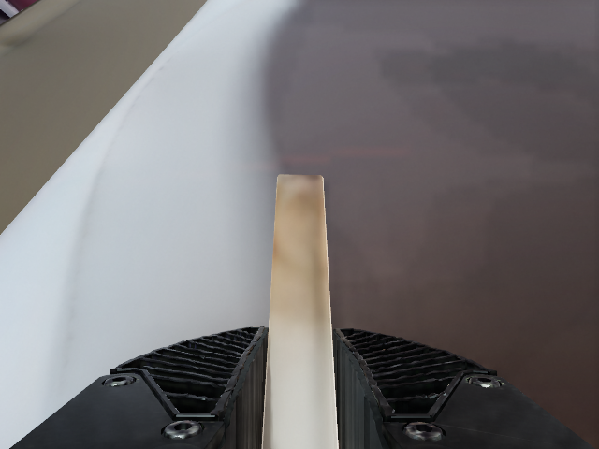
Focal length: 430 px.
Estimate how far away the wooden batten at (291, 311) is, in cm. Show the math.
Actual span ~ 1.7 cm
Edge pixels: (269, 311), (330, 311)
Apparent span = 330 - 269 = 61 px
Depth = focal length * actual span / apparent span = 430 * 1.7 / 61 = 12.0 cm
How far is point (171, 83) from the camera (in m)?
0.323
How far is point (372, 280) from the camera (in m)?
0.198
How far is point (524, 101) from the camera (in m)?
0.307
